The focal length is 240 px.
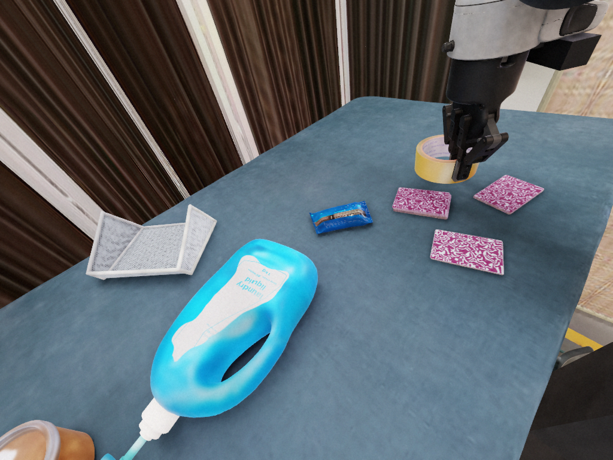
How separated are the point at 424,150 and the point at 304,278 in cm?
33.2

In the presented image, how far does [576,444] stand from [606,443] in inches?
2.59

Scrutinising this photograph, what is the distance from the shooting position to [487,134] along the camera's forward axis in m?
0.295

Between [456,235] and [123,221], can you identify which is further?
[123,221]

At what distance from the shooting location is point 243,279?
1.020 ft

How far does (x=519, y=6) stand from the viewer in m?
0.217

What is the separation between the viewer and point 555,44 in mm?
252

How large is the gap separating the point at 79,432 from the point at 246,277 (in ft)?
0.863

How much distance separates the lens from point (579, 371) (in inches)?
16.59

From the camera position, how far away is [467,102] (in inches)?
11.37

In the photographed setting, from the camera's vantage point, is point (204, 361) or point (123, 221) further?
point (123, 221)

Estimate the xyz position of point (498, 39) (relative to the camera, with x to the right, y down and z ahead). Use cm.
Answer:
(19.2, -19.1, 23.6)

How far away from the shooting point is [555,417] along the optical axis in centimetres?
40.7

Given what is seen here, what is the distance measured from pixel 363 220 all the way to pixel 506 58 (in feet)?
0.864

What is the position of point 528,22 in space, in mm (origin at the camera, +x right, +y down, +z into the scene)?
(212, -198, 225)

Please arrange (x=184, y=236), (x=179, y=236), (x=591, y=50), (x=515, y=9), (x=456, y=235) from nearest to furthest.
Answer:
(x=515, y=9) < (x=591, y=50) < (x=456, y=235) < (x=184, y=236) < (x=179, y=236)

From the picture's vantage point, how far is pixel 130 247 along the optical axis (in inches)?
20.75
